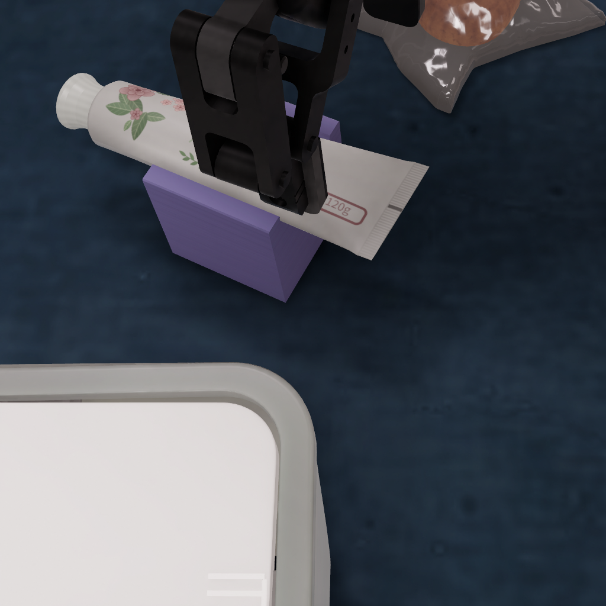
What distance separates the purple holder near (207, 216) from the camera? No need to be exact. Tell me briefly. -> Somewhere near 0.48 metres.
Tell me the distance from the camera to pixel (179, 183). No need to be exact. Tell me briefly. -> 0.48 metres or so.
Find the depth of pixel (574, 356). No need to be exact. Answer in a sentence. -> I'd say 0.49 metres.
Estimate depth: pixel (515, 380). No need to be exact. Tell me briefly. -> Roughly 0.49 metres.
How far off is the purple holder near (207, 216) from pixel (379, 431)? No need to be exact. Tell me briefly. -> 0.13 metres or so.
I'd like the distance from the camera to pixel (395, 243). No need to be exact. Answer in a sentence. -> It's roughly 0.53 metres from the lens.
